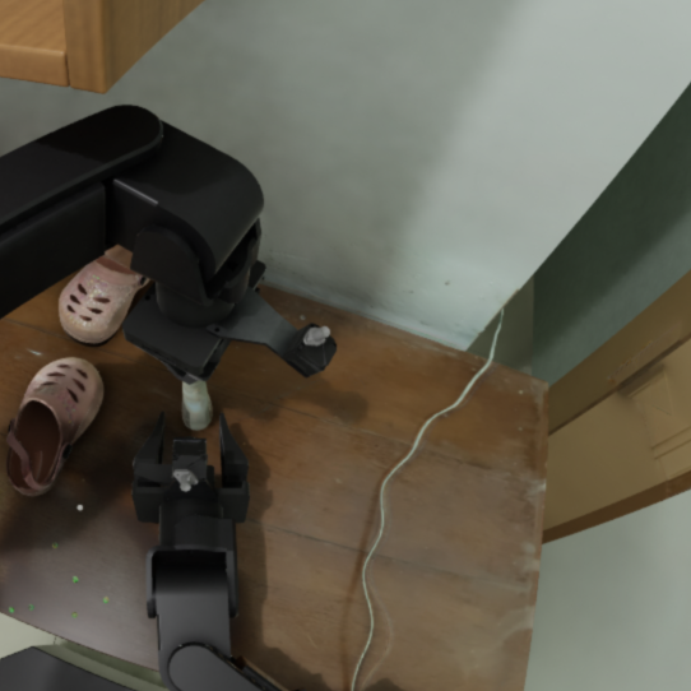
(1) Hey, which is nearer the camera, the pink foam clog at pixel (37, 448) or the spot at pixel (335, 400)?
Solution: The pink foam clog at pixel (37, 448).
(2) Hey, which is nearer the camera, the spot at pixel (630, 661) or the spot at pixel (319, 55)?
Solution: The spot at pixel (319, 55).
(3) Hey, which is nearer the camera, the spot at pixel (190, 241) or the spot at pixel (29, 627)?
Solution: The spot at pixel (190, 241).
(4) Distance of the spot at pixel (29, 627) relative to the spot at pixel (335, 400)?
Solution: 111.2cm.
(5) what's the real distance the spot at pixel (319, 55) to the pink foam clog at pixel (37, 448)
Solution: 46.6cm.
